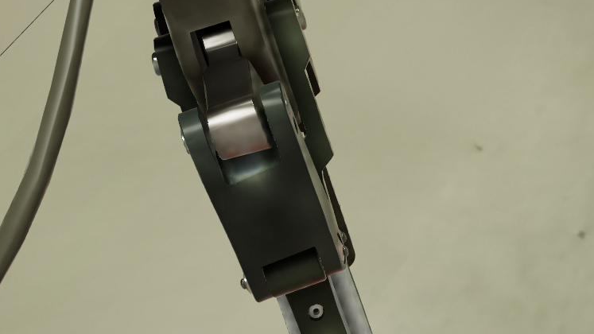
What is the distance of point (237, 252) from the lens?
13.35 inches

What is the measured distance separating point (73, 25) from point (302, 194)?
7.2 cm

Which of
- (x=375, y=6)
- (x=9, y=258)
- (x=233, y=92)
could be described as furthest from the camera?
(x=375, y=6)

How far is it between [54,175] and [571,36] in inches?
27.57

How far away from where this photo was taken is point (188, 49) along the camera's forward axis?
0.34 m

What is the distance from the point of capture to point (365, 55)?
73.71 inches

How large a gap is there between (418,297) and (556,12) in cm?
48.8

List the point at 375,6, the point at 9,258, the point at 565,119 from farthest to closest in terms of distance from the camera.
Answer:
the point at 375,6, the point at 565,119, the point at 9,258

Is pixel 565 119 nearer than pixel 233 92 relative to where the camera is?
No

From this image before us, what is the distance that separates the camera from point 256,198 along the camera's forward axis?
0.33 m

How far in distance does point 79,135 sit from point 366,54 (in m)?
0.39

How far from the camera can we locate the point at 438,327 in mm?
1629

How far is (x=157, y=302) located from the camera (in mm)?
1649

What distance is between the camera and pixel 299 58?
0.36 metres

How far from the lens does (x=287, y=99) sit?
0.32 metres

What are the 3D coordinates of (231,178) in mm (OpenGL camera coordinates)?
(-15, -3, -328)

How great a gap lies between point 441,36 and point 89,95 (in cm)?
47.1

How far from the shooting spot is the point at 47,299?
5.417ft

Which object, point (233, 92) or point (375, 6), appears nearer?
point (233, 92)

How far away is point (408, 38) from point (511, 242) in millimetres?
341

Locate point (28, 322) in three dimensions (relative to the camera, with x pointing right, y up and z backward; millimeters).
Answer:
(-314, -181, -1633)

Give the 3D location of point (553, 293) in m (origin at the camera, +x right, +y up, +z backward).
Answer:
(0.297, -0.147, -1.656)

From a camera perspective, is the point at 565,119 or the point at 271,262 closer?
the point at 271,262
